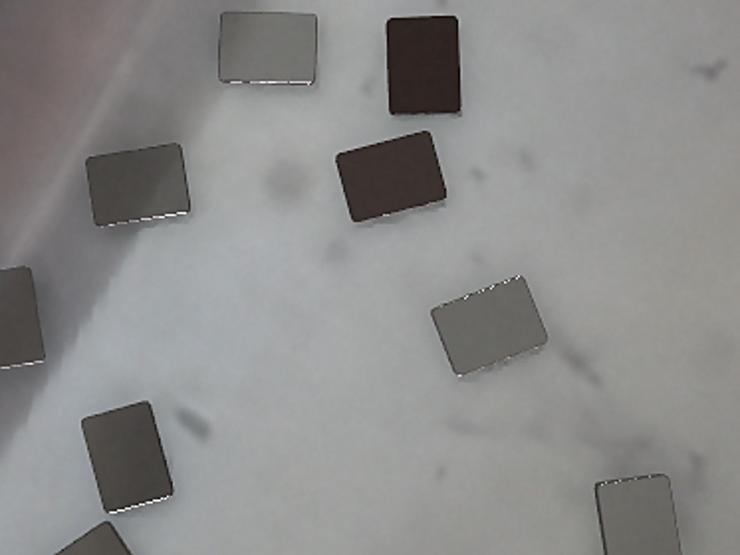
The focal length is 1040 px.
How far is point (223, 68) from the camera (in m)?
0.20
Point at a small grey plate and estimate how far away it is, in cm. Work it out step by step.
Position in the image: (246, 44)
Edges: (218, 48), (316, 48)
Apparent span = 316 − 218 = 98 px
True span ≈ 1.9 cm
Depth = focal length × true span ÷ apparent span = 1040 × 1.9 ÷ 98 = 20.2 cm
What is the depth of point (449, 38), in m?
0.20
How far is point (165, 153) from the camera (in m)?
0.20
